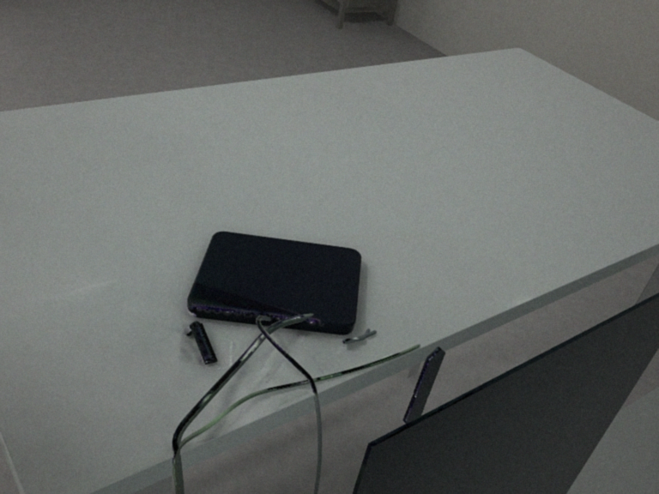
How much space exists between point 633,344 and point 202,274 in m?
0.56

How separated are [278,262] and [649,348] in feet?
1.79

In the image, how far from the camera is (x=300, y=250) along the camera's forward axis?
75.6 cm

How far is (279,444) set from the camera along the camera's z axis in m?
1.70

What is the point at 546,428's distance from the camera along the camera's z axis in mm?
876

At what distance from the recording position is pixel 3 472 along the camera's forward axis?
59.90 inches

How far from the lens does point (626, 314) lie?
0.80 m

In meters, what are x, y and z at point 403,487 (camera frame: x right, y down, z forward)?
(0.076, 0.247, 0.707)

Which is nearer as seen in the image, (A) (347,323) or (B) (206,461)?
(A) (347,323)

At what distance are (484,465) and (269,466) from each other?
3.061 feet

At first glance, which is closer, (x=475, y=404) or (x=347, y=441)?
(x=475, y=404)

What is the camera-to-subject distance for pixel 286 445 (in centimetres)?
170.6

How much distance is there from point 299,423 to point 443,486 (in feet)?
3.37

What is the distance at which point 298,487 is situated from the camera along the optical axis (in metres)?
1.62

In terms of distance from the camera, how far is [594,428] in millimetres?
1017

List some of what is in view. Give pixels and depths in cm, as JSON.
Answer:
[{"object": "black box", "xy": [250, 262], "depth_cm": 72.6}, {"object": "small black clip", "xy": [204, 351], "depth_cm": 62.6}]

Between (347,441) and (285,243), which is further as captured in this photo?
(347,441)

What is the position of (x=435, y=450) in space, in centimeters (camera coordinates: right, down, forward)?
(10.7, 20.6, 69.8)
